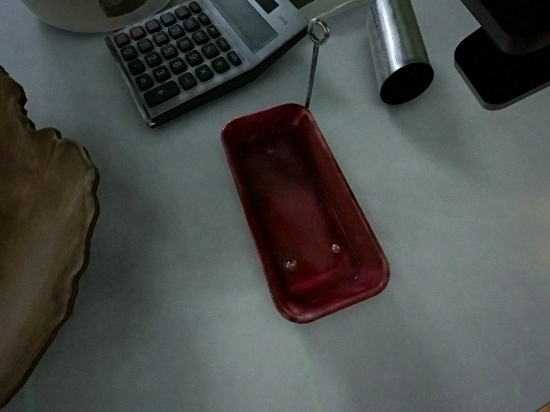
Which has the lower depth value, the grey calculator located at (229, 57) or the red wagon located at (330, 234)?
The red wagon

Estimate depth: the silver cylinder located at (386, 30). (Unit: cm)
14.6 cm

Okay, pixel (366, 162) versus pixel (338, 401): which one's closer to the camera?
Pixel (338, 401)

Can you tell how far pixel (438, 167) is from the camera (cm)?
14.1 cm

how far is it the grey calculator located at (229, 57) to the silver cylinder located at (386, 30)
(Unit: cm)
11.7 cm

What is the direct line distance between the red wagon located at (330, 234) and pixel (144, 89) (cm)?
16.8 cm

